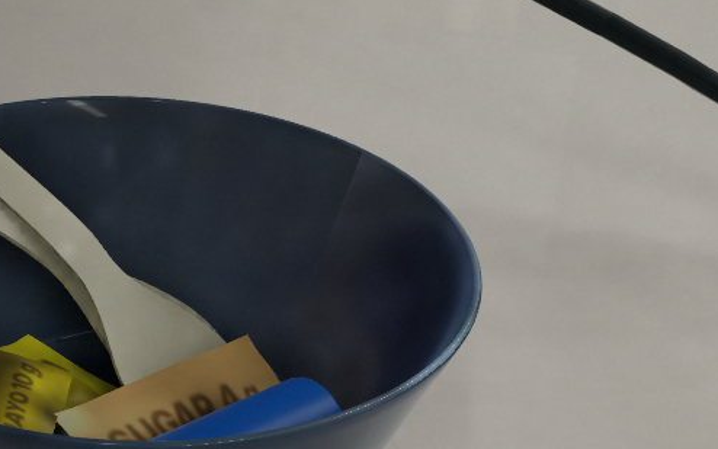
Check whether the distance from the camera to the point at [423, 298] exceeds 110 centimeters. no
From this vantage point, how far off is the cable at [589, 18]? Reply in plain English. Seen from the camera, the cable at [589, 18] lies at a depth of 72.8 centimeters.
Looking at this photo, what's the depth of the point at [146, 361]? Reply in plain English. In camera coordinates, the point at [146, 361] has a depth of 63.4 centimeters.
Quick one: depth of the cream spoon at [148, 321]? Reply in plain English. Along the camera's viewing axis, the cream spoon at [148, 321] is 63.7 centimeters out.
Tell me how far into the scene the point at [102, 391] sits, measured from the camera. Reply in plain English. The camera is separated from the point at [102, 391] by 63.6 centimeters.
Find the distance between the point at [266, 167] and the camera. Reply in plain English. In this image, the depth of the point at [266, 167] is roughly 65.5 centimeters.
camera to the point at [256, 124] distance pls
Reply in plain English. The distance from the camera to the point at [256, 124] comes out to 65.6 centimeters.
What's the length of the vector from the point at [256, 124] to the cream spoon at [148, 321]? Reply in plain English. Straight-line distance, the point at [256, 124] to the cream spoon at [148, 321]: 6.5 centimeters.
